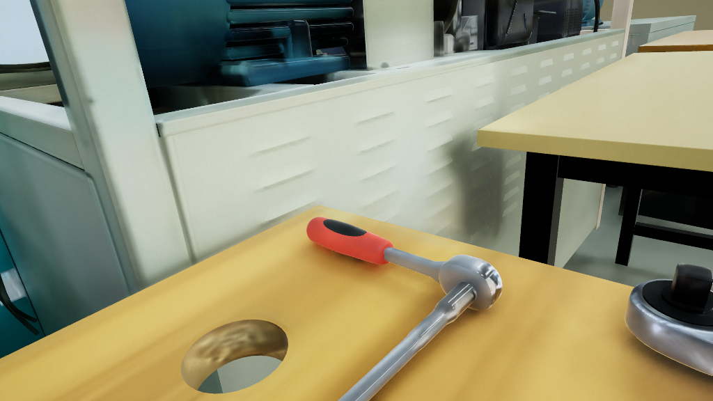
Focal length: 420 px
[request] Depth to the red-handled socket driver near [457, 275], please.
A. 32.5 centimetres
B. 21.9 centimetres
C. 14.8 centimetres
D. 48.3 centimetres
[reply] B.
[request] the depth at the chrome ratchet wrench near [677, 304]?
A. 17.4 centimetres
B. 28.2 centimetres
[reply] A.
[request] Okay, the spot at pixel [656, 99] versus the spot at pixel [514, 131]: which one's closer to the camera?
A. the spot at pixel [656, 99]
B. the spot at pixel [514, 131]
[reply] B.
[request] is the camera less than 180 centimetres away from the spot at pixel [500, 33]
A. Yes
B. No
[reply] A.
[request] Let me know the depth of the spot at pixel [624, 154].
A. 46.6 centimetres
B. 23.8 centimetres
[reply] A.
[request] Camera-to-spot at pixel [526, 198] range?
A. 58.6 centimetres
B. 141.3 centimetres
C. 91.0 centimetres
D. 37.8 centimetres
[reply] A.
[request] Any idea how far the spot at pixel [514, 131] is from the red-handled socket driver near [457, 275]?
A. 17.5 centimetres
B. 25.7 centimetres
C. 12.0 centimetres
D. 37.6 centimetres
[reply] D.
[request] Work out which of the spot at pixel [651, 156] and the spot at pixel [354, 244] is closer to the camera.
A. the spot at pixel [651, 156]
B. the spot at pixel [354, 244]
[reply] B.
